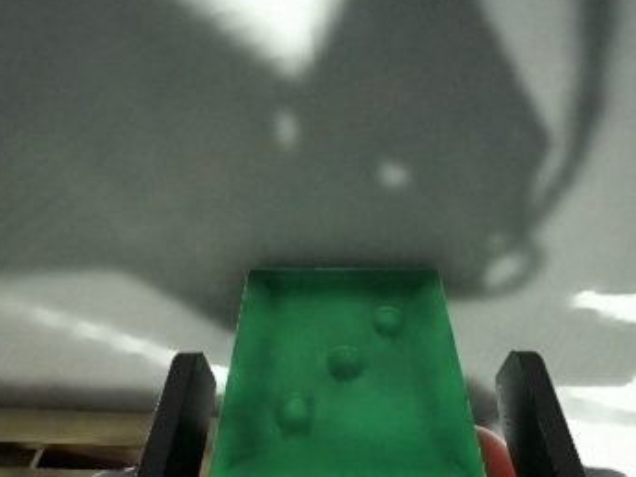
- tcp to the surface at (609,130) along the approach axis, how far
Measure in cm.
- about 0.9 centimetres
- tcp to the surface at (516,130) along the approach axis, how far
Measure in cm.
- about 0.9 centimetres
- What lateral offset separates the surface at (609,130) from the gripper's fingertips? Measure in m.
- right by 0.052 metres
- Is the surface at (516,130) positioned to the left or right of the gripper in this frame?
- right
